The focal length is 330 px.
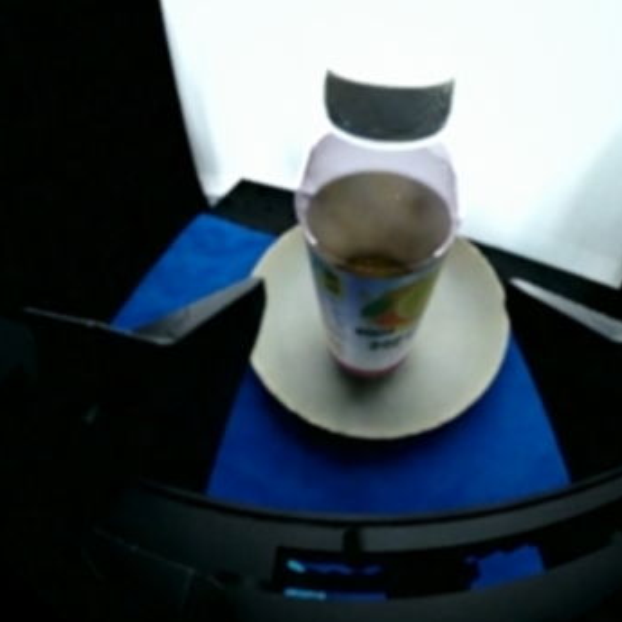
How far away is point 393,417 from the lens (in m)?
0.209

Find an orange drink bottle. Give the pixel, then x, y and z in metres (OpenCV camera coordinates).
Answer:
(415, 204), at (0.031, -0.031, 0.090)

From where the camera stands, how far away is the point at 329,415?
21.1 cm

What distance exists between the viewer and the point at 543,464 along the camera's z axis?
176mm

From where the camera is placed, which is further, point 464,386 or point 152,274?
point 152,274

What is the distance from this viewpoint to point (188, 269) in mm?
306

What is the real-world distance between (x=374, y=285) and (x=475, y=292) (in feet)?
0.557

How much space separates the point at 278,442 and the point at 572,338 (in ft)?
0.644

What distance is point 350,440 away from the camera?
0.213 metres

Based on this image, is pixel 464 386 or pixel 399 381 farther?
pixel 399 381

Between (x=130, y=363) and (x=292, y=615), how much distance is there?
0.049 metres

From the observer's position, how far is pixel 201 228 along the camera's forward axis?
0.333m

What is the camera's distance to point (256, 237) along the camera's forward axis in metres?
0.318

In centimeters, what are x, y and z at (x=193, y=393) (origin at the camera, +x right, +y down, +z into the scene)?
(-2.8, 2.0, 7.3)

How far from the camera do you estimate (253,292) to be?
0.331ft

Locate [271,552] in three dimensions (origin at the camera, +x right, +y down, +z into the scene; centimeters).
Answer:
(-0.7, 3.4, 3.8)

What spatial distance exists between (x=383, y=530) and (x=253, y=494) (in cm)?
20.6

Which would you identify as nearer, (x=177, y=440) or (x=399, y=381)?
(x=177, y=440)
